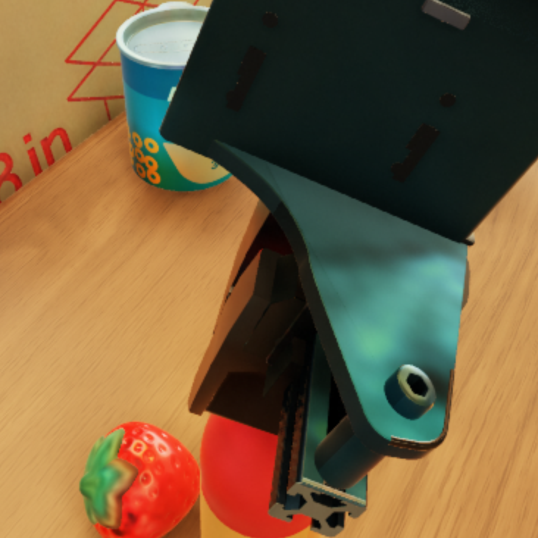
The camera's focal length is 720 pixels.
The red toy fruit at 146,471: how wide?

Looks like 4 cm.

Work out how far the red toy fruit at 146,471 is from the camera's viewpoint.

Approximately 23 cm.

